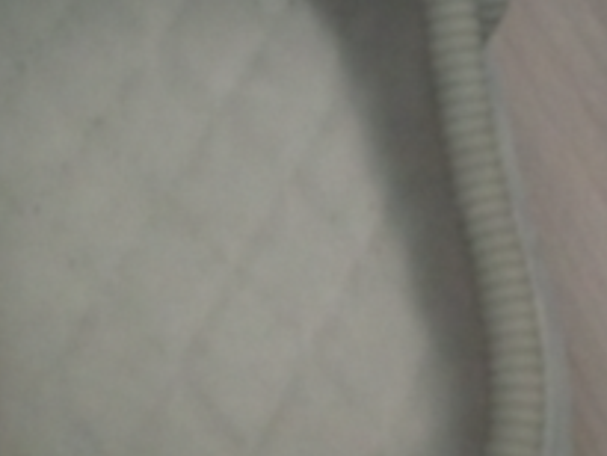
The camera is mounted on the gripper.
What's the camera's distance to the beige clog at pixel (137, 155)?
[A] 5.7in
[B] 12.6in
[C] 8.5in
[C] 8.5in
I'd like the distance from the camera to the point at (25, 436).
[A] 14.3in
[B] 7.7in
[B] 7.7in
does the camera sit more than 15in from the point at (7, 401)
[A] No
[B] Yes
[A] No
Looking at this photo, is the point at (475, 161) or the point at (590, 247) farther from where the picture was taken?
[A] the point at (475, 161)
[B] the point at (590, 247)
[B] the point at (590, 247)
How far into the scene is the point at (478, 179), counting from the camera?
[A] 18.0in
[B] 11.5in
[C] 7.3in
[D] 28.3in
[C] 7.3in
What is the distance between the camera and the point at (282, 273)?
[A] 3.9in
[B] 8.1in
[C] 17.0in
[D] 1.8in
[B] 8.1in
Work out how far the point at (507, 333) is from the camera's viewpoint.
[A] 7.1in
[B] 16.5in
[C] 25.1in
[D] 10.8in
[A] 7.1in
